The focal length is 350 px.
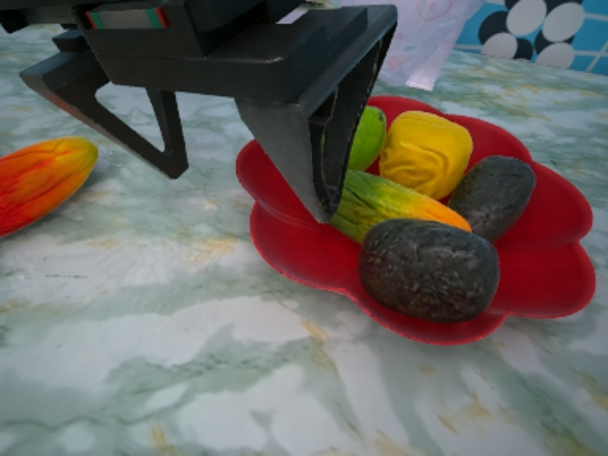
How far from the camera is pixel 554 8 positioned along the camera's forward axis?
55.3 centimetres

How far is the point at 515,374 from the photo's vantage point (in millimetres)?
215

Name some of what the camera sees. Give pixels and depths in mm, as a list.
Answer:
- dark fruit (399, 274): 193 mm

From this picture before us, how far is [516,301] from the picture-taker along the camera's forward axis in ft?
0.72

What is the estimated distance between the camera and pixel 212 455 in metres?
0.17

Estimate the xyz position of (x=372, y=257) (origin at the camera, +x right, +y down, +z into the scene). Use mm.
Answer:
(40, 17, 205)

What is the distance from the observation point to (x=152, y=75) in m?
0.09

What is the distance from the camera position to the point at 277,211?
26.3cm

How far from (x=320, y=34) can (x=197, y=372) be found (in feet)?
0.62

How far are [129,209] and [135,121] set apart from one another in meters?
0.14

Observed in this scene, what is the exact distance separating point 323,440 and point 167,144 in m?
0.18

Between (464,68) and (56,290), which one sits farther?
(464,68)

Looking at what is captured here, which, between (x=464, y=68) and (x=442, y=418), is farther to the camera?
(x=464, y=68)

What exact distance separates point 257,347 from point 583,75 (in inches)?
25.90

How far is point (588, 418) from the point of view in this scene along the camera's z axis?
0.657 ft

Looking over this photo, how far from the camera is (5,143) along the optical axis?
1.095ft

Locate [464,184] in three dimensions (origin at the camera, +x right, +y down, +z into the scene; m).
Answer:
(0.121, -0.033, 0.262)

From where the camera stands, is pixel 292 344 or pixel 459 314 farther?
pixel 292 344
